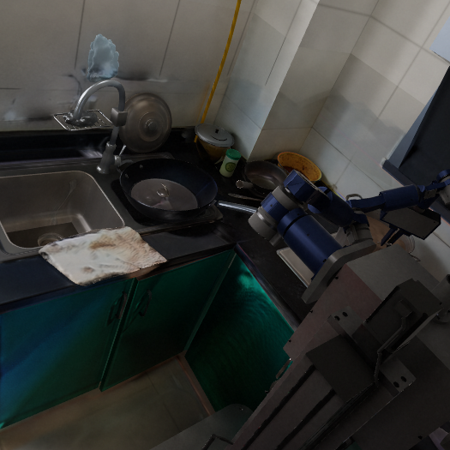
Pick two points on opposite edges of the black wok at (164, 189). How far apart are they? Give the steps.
Actual size ≈ 33.1 cm
Endpoints: (122, 189), (217, 189)
Apparent size = 217 - 122 = 95 px
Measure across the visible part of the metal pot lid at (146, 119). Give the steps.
Actual size ≈ 23.4 cm
Endpoints: (139, 154), (153, 93)
Apparent size = √((153 - 139)² + (154 - 93)²) = 63 px
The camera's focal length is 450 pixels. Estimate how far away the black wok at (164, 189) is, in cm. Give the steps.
Distance from the camera = focal length · actual size / apparent size = 450 · 33.1 / 95 = 156.8 cm
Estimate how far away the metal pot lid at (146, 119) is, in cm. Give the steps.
Distance from the camera = focal length · actual size / apparent size = 450 · 23.4 / 63 = 167.1 cm
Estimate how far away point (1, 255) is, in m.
1.176
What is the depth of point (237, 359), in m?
1.669
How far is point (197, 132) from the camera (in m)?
1.825
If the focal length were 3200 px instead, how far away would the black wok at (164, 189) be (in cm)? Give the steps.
Distance from the camera = focal length · actual size / apparent size = 3200 · 33.1 / 95 = 1114.9 cm
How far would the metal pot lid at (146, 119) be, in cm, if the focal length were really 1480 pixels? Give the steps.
Distance from the camera = focal length · actual size / apparent size = 1480 · 23.4 / 63 = 549.7 cm
